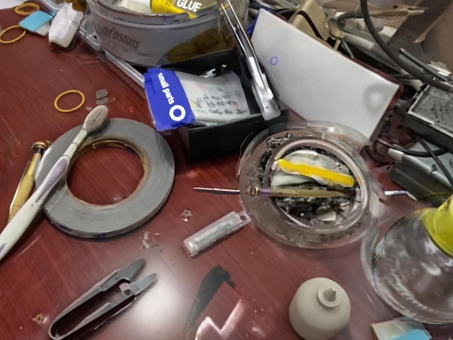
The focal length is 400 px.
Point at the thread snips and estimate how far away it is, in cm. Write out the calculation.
Position in the image: (82, 329)
Opposite edges: (89, 289), (109, 317)
Size in pixels = √((109 − 89)² + (317 − 289)²) = 34 px
Actual size ≈ 2.8 cm
Depth = focal length × actual size / size in pixels = 400 × 2.8 / 34 = 32.9 cm
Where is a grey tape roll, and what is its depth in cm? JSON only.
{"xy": [159, 183], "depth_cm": 38.8}
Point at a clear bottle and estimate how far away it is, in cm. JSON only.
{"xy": [449, 291], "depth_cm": 27.1}
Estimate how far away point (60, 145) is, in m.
0.42
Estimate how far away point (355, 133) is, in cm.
39.6
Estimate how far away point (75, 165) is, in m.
0.41
